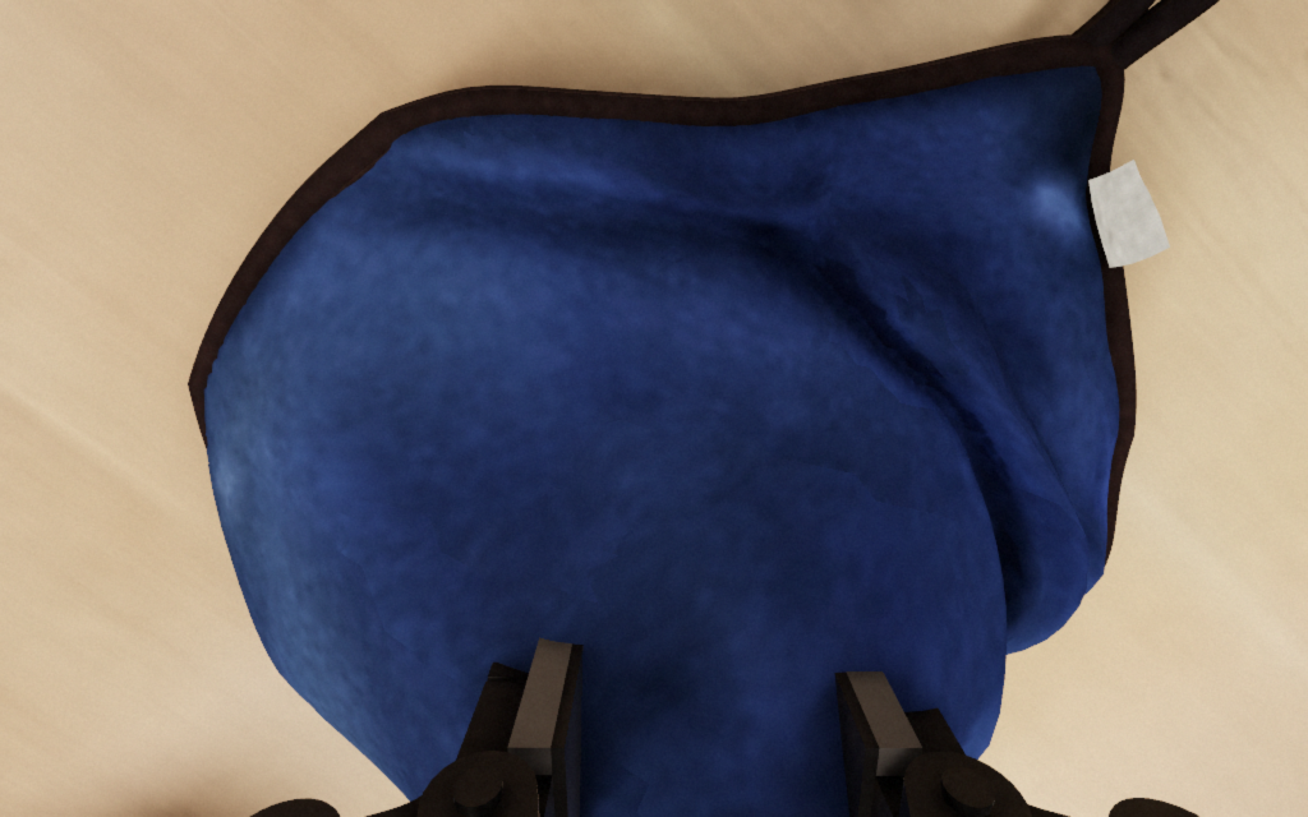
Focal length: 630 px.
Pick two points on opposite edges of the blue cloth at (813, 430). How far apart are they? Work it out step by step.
Actual size ≈ 19.3 cm
Endpoints: (217, 511), (1136, 387)
Size in the image = sqrt((1136 - 217)^2 + (511 - 387)^2) = 927 px
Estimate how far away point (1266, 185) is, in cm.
16.2
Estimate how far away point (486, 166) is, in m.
0.12
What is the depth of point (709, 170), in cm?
12.8
